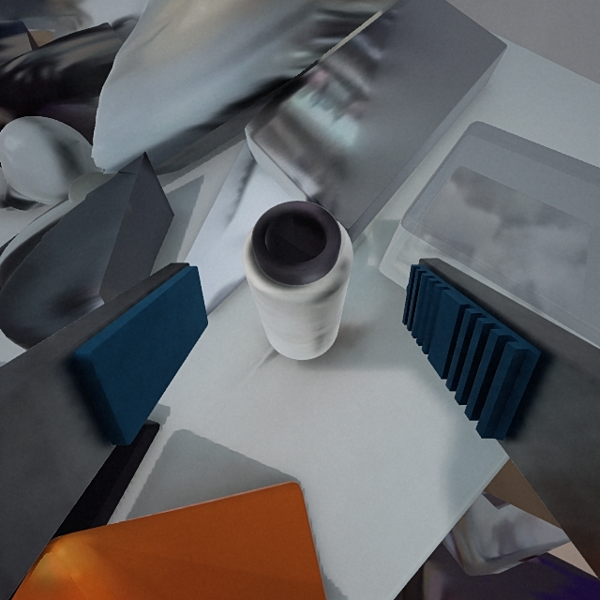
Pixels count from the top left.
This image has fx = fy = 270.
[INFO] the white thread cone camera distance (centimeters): 8.8
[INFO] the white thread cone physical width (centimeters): 4.1
